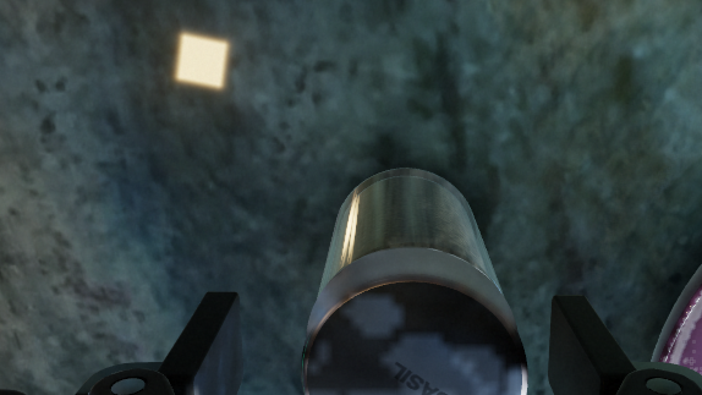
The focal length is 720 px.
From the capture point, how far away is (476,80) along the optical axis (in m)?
0.213

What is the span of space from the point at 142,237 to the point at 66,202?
0.083 ft

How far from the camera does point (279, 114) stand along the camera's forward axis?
21.8 cm

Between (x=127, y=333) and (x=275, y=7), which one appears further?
(x=127, y=333)

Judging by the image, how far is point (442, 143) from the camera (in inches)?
8.59

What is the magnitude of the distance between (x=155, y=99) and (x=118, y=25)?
23mm

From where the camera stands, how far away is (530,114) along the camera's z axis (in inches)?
8.45

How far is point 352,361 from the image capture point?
0.139 metres

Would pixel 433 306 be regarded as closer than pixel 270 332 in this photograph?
Yes

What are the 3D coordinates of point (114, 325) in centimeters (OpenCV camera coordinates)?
(-7.7, 4.2, 23.9)

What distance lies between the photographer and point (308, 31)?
212 mm

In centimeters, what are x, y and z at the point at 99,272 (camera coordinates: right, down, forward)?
(-8.0, 2.4, 23.4)

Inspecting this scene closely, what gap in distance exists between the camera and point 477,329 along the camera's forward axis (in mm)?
134

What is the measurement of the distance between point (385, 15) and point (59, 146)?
10.6 centimetres

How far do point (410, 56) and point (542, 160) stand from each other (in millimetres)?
51

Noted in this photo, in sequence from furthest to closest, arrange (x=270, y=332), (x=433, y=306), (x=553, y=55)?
(x=270, y=332) > (x=553, y=55) > (x=433, y=306)

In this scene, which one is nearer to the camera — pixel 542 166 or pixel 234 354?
pixel 234 354

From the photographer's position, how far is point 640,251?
22.4 cm

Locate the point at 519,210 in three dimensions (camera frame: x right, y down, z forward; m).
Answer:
(0.053, 0.004, 0.222)

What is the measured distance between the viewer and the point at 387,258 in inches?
5.59

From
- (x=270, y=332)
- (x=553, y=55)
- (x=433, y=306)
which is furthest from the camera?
(x=270, y=332)

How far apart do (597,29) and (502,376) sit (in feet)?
0.385

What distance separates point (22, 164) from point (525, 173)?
154 millimetres
